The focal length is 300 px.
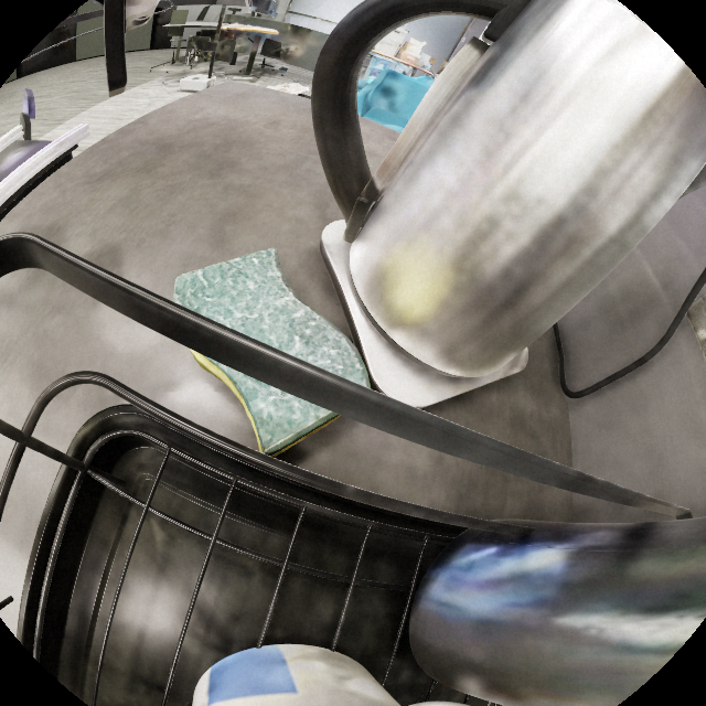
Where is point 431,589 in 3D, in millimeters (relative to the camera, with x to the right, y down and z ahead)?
(31, 93, 92)

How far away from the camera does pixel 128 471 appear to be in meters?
0.10

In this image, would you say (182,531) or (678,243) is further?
(678,243)

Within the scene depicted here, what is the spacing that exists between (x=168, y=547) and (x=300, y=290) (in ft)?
0.58

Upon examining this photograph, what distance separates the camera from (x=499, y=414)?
0.22 m

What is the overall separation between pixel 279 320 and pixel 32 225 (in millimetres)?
266

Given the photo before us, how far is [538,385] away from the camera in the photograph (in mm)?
254

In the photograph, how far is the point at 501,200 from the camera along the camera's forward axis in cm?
10.3

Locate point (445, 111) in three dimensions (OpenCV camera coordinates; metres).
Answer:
(0.045, -0.119, 0.112)

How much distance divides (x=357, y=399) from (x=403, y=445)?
0.493 ft

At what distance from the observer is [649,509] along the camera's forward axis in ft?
0.22

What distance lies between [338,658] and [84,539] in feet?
0.38

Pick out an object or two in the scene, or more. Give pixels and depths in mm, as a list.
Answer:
- black wire dish rack [377,406]: 42 mm
- black cord [618,375]: 188 mm
- silver metal kettle [434,238]: 134 mm

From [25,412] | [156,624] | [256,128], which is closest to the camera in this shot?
[156,624]

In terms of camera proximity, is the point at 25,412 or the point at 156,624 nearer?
the point at 156,624

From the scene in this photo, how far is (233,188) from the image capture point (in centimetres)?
23.5

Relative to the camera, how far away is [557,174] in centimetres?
8.3

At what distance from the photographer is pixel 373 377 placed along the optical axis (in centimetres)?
18.0
